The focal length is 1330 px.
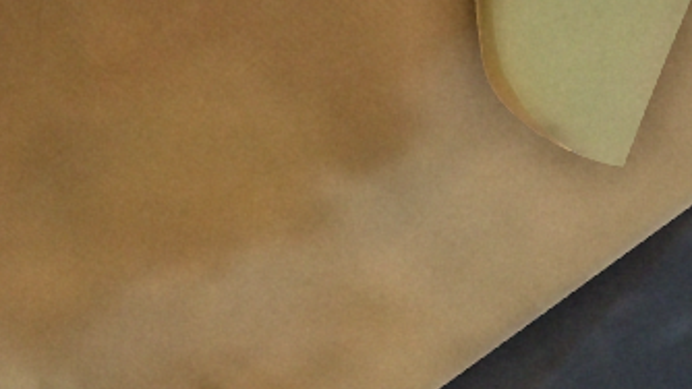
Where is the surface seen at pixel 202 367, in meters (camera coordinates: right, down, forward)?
(-0.025, 0.030, 0.232)

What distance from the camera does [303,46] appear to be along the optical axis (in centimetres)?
20.5

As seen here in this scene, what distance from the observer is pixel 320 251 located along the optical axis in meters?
0.22

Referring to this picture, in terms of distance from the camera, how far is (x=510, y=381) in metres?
0.25

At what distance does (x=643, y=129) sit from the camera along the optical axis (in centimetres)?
21.4

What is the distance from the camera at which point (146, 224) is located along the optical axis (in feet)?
0.71

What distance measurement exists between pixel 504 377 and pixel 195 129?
0.08m

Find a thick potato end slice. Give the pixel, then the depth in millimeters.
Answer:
(570,5), 192 millimeters

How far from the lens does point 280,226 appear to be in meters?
0.22

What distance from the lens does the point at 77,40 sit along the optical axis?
0.663ft

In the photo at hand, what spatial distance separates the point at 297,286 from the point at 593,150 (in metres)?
0.06

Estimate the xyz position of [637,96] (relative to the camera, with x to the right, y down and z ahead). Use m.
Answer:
(0.043, -0.015, 0.199)

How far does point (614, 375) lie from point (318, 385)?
0.188 feet

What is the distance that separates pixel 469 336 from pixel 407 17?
60 mm

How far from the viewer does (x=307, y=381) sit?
23.4cm
